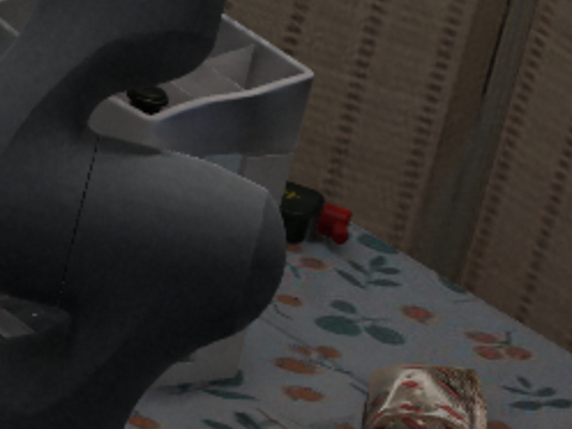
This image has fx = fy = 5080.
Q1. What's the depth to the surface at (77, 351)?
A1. 3.09 m.

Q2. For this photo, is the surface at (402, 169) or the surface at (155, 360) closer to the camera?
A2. The surface at (155, 360).

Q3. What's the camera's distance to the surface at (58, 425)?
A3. 3.10 m.

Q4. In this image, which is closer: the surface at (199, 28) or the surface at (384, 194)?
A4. The surface at (199, 28).

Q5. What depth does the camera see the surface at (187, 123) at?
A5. 3.65 m.

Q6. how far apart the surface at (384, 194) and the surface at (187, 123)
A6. 0.80 m.

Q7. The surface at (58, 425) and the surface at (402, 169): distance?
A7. 1.36 m.

